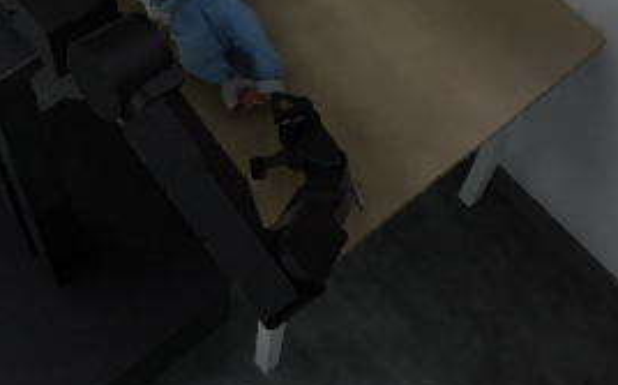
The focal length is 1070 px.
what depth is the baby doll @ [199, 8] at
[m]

Approximately 1.88 m.

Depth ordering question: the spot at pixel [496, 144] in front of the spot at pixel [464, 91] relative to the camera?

no

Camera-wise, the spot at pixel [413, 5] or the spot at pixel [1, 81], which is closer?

The spot at pixel [1, 81] is closer to the camera.

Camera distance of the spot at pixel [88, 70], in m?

Roughly 1.43 m from the viewpoint.

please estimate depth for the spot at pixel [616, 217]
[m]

Roughly 2.39 m.

